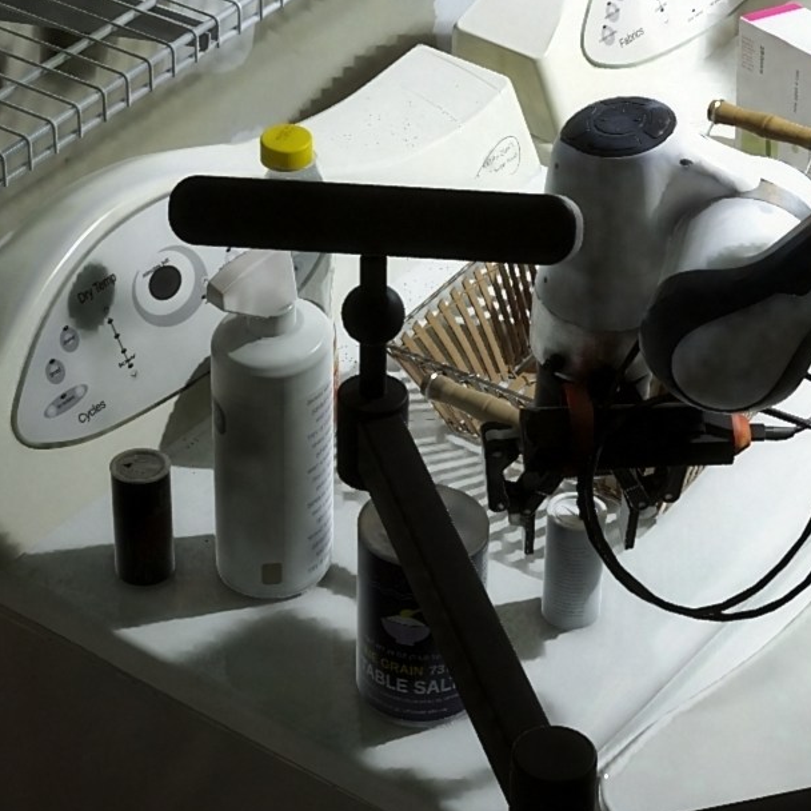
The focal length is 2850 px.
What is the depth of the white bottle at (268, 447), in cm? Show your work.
True span ≈ 8.1 cm
Edges: (213, 447), (333, 447)
Apparent span = 333 − 213 = 120 px
Distance from the camera = focal length × true span / apparent span = 2850 × 8.1 / 120 = 192.4 cm
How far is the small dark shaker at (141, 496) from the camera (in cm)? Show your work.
True span ≈ 9.7 cm
Edges: (139, 448), (145, 585)
Apparent span = √((145 − 139)² + (585 − 448)²) = 137 px
Distance from the camera = focal length × true span / apparent span = 2850 × 9.7 / 137 = 201.8 cm
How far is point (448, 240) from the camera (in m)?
1.187
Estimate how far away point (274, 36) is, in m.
2.703
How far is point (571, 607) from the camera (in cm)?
194.9
